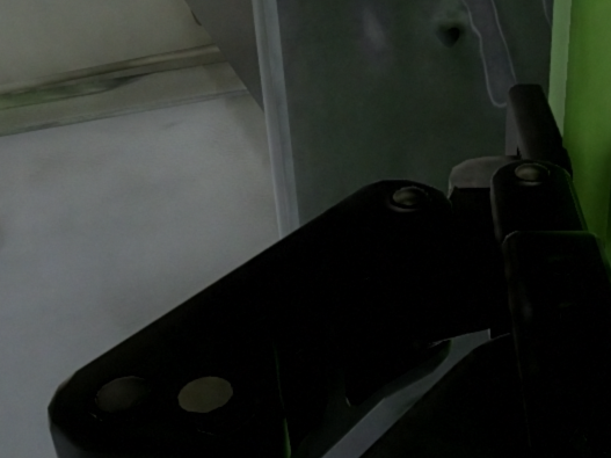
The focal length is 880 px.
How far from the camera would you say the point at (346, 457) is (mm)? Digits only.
294
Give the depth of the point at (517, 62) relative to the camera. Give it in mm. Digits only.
244
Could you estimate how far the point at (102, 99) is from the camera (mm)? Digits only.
901
